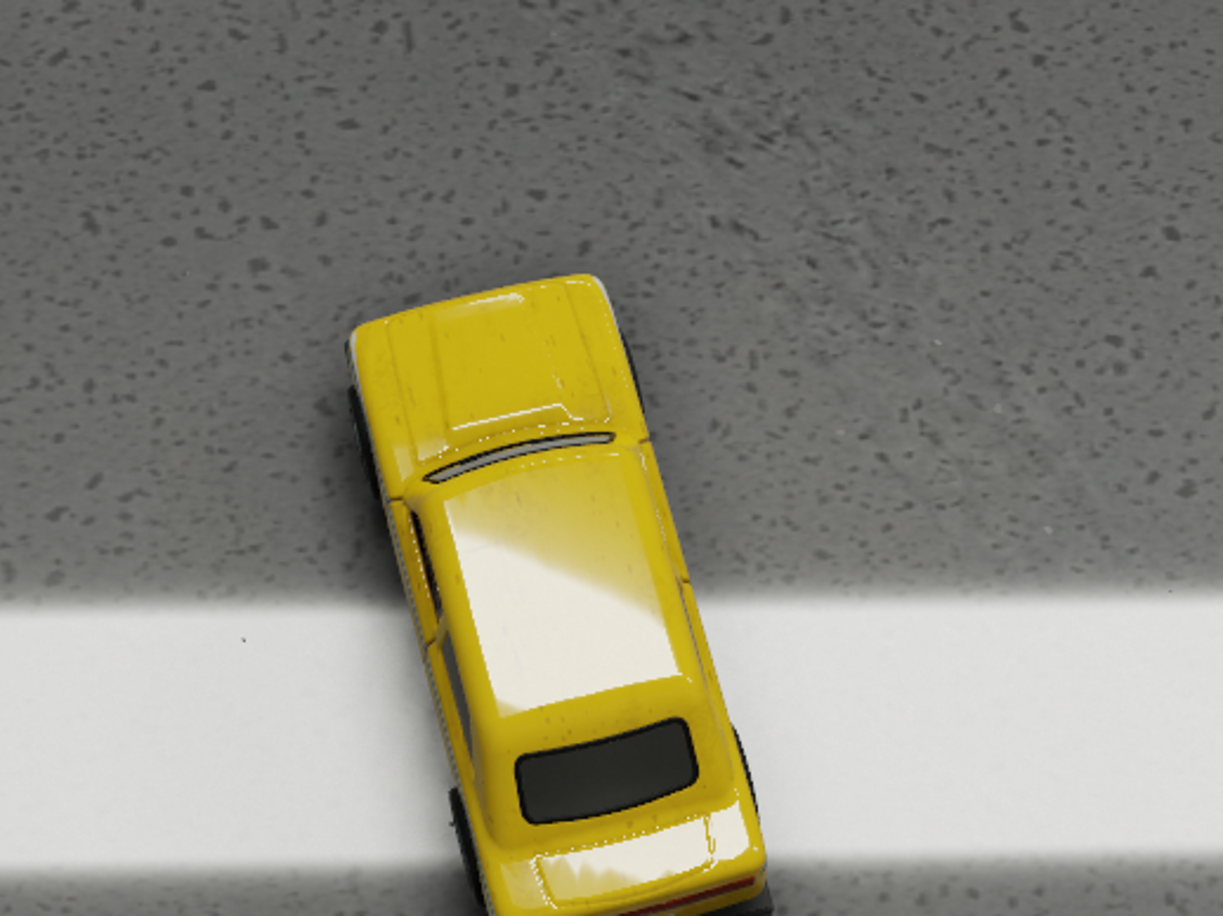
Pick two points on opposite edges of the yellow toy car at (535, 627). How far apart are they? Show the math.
Actual span ≈ 4.1 cm
Edges: (422, 656), (691, 588)
Apparent span = √((691 - 422)² + (656 - 588)²) = 277 px
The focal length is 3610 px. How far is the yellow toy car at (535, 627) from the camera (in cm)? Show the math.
Distance from the camera = focal length · actual span / apparent span = 3610 · 4.1 / 277 = 53.4 cm
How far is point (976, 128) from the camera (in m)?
0.594
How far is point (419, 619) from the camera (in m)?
0.533
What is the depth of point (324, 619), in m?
0.558
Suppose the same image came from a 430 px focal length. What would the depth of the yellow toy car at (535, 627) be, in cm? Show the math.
Distance from the camera = focal length · actual span / apparent span = 430 · 4.1 / 277 = 6.4 cm
